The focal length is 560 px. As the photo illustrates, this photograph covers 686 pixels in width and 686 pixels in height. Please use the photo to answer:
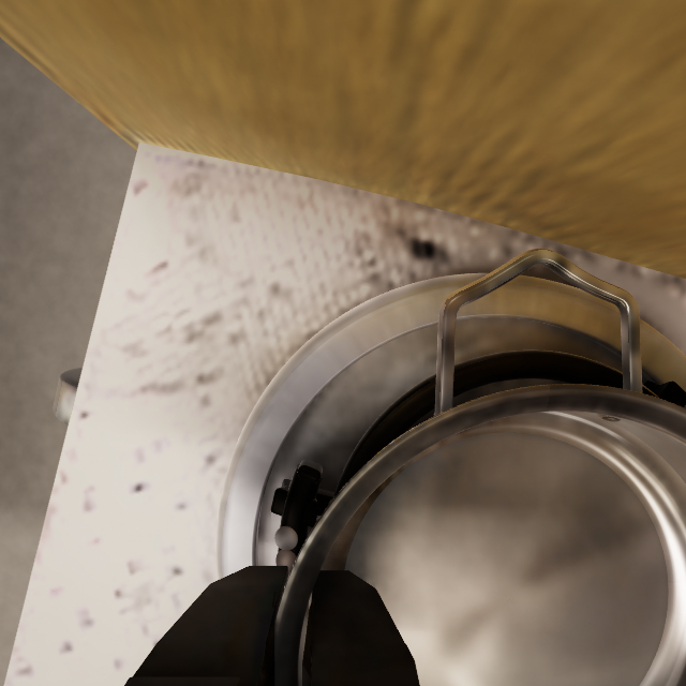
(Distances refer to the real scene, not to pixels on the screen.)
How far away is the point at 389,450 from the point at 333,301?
6.1cm

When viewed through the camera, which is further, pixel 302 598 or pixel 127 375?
pixel 127 375

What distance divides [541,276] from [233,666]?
0.366 ft

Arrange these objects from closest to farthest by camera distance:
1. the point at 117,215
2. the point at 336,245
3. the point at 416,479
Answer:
1. the point at 416,479
2. the point at 336,245
3. the point at 117,215

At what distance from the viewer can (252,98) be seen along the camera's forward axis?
9.8 cm

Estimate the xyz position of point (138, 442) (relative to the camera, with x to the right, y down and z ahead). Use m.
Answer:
(-0.053, 0.026, 0.146)

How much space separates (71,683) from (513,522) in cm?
12.3

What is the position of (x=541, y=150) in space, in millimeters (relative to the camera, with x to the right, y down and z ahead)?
(31, -30, 89)

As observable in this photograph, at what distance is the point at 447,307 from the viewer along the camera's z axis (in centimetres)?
9.5

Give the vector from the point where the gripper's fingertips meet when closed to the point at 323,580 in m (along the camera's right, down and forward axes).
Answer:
(0.004, -0.012, -0.006)

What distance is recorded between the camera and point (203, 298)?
145 millimetres

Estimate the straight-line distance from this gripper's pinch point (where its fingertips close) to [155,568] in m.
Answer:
0.055

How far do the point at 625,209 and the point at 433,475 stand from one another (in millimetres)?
65

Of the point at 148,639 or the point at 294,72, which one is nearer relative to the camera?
the point at 294,72

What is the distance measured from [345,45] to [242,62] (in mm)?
20

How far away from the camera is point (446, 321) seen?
0.094 m

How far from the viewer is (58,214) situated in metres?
0.752

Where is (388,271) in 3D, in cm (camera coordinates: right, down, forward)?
(1.2, -1.8, 14.4)

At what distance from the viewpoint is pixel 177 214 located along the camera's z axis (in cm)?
14.5

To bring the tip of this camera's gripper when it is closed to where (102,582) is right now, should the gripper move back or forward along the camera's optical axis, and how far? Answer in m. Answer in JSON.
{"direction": "forward", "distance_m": 0.037}

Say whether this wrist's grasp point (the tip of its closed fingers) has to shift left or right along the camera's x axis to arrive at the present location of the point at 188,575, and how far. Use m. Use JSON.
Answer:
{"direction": "left", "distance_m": 0.032}

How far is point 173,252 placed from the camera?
145 mm

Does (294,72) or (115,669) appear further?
(115,669)

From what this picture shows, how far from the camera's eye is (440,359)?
0.313 ft

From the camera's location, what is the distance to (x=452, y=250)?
0.144 metres

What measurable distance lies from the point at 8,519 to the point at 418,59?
878 millimetres

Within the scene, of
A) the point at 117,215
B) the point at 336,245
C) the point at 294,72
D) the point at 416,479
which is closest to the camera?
the point at 294,72
